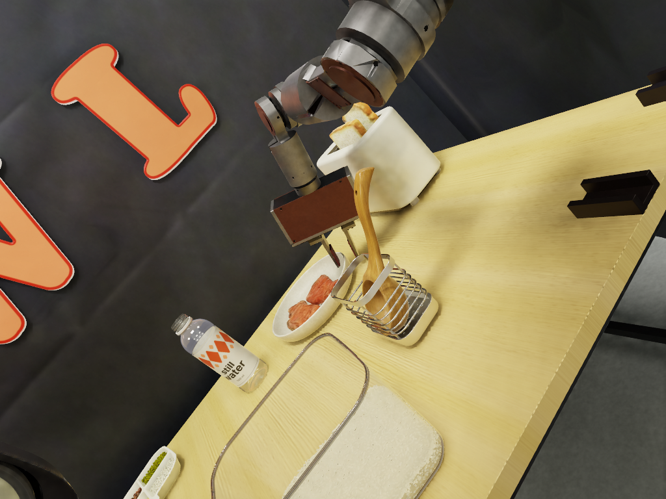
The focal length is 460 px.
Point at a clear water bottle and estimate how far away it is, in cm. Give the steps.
Location: (244, 371)
Opposite edges: (175, 320), (262, 381)
Size in pixels = sqrt((262 - 175)^2 + (381 - 320)^2) = 106 px
Physical size ≈ 19.6 cm
Depth = focal length * physical size / size in pixels = 460 * 19.6 / 106 = 85.1 cm
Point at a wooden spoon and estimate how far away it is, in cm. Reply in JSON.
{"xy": [379, 266], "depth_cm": 58.8}
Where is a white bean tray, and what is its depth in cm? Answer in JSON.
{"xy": [170, 480], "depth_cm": 86.0}
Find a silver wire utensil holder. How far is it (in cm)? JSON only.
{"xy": [408, 333], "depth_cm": 58.1}
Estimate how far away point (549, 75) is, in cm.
111.2
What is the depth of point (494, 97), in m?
1.29
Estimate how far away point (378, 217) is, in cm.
100.4
